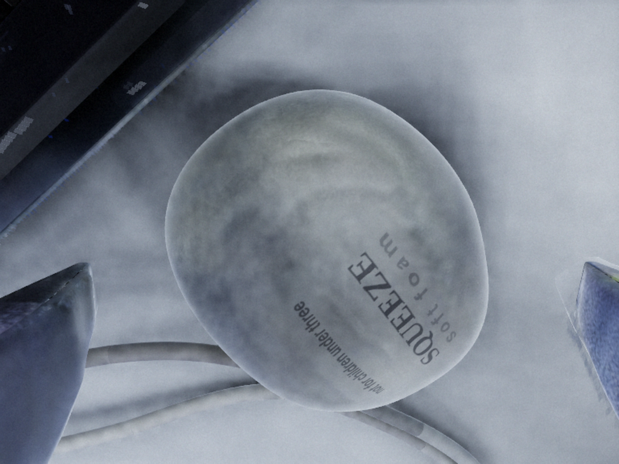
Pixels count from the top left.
depth from camera for the white charging cable near 79,442
In cm, please.
16.1 centimeters
Which is nearest the camera out of the spot at 339,341 and the spot at 600,99?
the spot at 339,341
Please determine how far apart the white charging cable near 79,442 and the spot at 68,241 are. In cm, please.
5.4 centimeters
From the camera, how far is the spot at 68,241? In cm, please.
15.3 centimeters
How far does the spot at 331,364 lie from the point of view of this shot? In cm, please.
10.8 centimeters
Please determine how far apart the spot at 600,99 and the spot at 157,389 are. In cm, please.
13.5 centimeters
Guess how far the spot at 575,196 is from the lens. In cm, please.
14.7 centimeters
